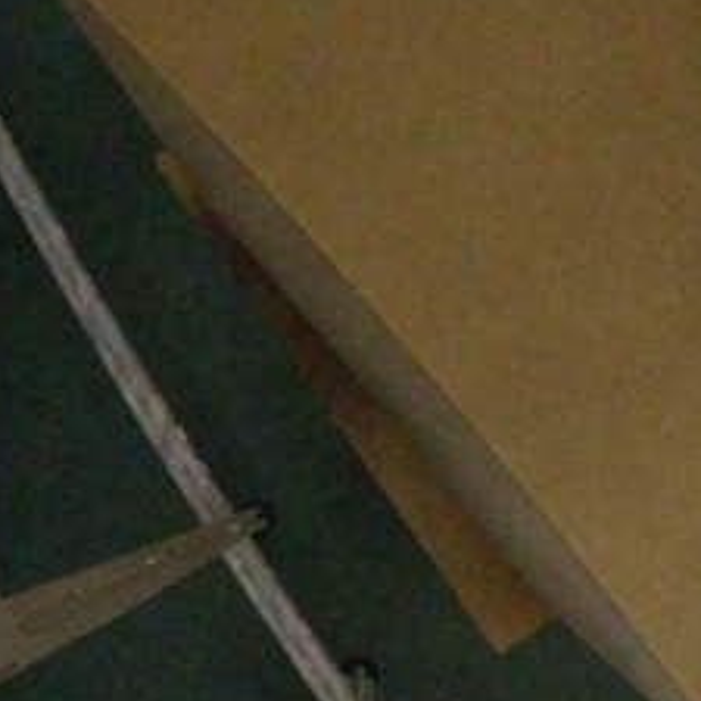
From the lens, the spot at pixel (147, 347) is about ninety-eight centimetres away.
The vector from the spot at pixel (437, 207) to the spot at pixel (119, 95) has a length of ninety-nine centimetres.
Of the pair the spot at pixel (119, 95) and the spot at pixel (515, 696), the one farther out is the spot at pixel (119, 95).
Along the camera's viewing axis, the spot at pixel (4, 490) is ninety-six centimetres out.
